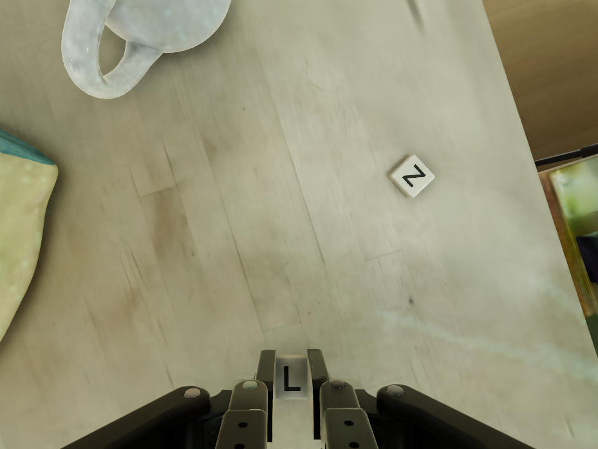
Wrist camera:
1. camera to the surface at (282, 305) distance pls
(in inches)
From the viewpoint of this photo, the surface at (282, 305) is 8.3 in away.
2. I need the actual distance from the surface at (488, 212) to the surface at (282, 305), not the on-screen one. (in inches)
As the crow flies, the surface at (488, 212) to the surface at (282, 305) is 5.3 in.
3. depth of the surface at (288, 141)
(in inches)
The surface at (288, 141) sits 8.2 in from the camera.
